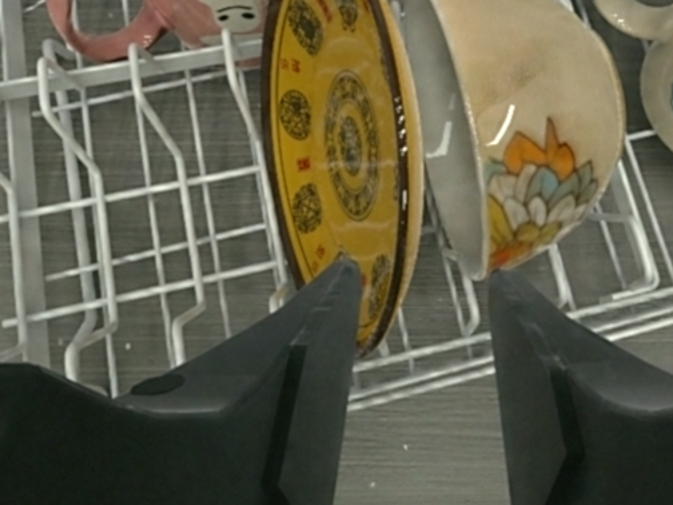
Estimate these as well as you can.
Would you say the small dark yellow plate located at (339, 122) is behind the beige bowl located at (525, 110), depth-wise, from the camera's view? Reply YES or NO.
=> YES
How far does the camera sit from pixel (521, 213)?
=> 0.192 metres
Where along the depth axis is pixel (602, 301), counting from the camera?
=> 0.265 metres
For this image, determine the depth of pixel (373, 56).
=> 0.201 metres
